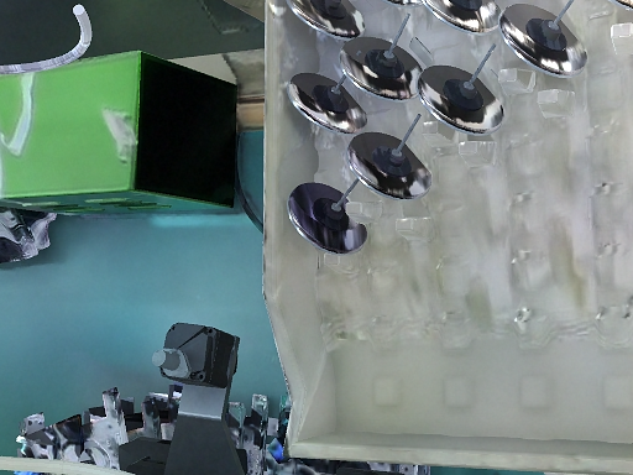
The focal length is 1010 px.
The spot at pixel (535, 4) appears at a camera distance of 0.418 metres.
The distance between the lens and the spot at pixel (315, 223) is 0.433 metres.
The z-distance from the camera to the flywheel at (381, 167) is 0.421 metres.
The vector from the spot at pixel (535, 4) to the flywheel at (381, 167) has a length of 0.093 metres.
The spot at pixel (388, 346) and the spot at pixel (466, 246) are 0.054 metres apart.
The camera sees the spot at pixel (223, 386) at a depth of 0.463 metres.
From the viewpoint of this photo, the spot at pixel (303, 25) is 0.461 metres away.
